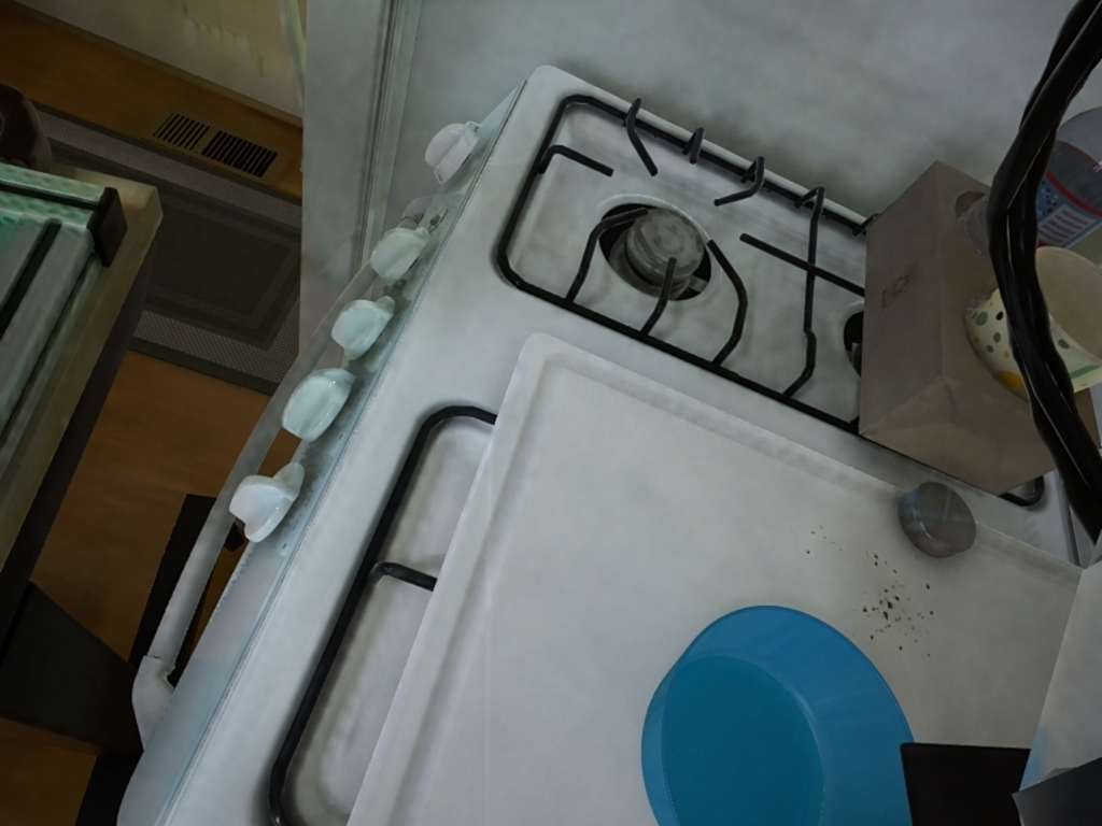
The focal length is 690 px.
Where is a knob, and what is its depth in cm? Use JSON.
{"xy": [365, 323], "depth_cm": 46.4}
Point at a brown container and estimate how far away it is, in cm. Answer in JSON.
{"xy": [933, 349], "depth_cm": 42.0}
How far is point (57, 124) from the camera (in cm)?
150.3
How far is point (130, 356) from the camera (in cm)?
131.2
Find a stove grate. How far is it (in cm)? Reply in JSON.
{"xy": [536, 167], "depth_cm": 52.1}
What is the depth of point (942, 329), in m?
0.417
